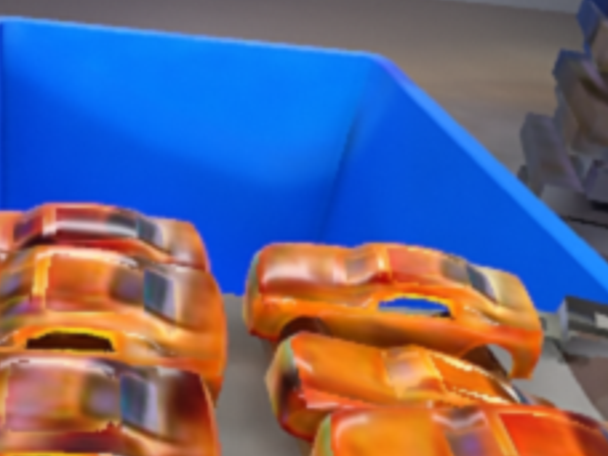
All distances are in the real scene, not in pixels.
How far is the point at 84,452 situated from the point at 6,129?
75.3 centimetres

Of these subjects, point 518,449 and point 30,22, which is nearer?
point 518,449

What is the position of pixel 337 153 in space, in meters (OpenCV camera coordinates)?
(0.036, -0.084, 1.020)

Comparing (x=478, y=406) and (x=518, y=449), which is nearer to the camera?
(x=518, y=449)

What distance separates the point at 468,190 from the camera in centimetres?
74.4

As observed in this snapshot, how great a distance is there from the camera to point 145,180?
982 millimetres

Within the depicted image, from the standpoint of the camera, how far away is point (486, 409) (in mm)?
294

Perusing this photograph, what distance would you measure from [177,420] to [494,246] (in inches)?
18.57

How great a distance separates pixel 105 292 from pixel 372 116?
69.4 cm

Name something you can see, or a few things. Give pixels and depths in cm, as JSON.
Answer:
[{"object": "toy car shell", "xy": [348, 292], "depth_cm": 36.2}]

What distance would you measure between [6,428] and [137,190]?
767 millimetres

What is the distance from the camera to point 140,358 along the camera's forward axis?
28.5 centimetres

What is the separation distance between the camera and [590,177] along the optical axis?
57.27 inches

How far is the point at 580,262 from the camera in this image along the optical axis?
23.41 inches

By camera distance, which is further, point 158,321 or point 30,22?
point 30,22

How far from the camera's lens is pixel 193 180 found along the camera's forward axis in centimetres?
99.5

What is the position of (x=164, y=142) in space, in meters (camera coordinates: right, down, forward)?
(-0.157, -0.095, 0.967)

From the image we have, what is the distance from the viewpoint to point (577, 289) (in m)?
0.592
